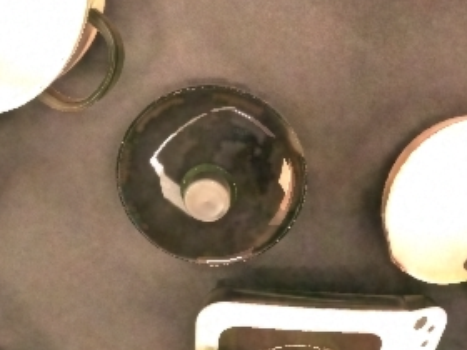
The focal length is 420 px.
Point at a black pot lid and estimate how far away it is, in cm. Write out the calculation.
Pixel: (232, 172)
Edge pixels: (117, 174), (306, 174)
Apparent size = 306 - 117 = 189 px
True size ~ 11.1 cm
Depth = focal length * true size / apparent size = 420 * 11.1 / 189 = 24.7 cm
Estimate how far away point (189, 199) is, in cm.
22.0
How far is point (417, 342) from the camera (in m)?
0.269
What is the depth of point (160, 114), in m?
0.221
